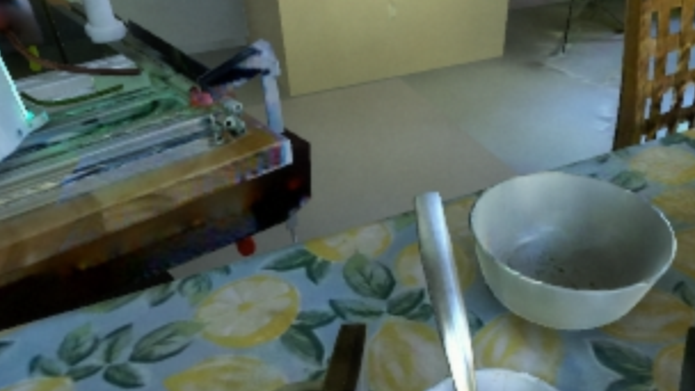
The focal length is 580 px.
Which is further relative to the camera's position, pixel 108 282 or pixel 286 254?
pixel 108 282

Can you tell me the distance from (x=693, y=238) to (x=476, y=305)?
0.22 metres

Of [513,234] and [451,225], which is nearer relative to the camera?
[513,234]

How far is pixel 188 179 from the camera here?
612mm

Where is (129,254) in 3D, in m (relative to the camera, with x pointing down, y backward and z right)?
(0.065, -0.627, -0.219)

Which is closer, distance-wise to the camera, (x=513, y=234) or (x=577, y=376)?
(x=577, y=376)

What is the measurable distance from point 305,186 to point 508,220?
0.33 m

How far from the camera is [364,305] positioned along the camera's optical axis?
0.45 m

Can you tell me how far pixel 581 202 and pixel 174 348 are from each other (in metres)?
0.34

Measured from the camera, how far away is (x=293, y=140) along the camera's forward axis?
72.7 cm

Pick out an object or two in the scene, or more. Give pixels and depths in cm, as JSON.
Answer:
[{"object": "white small bowl", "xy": [524, 248], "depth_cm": 47.6}, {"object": "silver spoon", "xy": [449, 302], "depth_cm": 26.7}]

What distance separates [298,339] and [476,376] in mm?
186

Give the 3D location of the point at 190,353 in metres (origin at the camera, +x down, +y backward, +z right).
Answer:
(0.114, -0.421, -0.108)

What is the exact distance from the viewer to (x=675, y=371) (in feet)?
1.21

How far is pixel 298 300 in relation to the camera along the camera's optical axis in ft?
1.50

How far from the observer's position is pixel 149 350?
0.43 m

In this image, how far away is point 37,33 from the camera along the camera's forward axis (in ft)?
2.54

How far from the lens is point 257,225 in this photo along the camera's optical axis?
0.72 m
